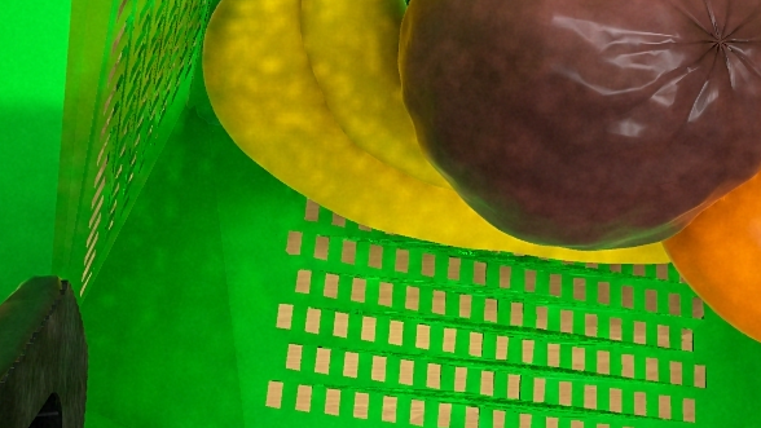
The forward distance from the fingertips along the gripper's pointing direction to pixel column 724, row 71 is 6 centimetres.
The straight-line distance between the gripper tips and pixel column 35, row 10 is 6 centimetres.
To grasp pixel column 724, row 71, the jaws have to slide right.
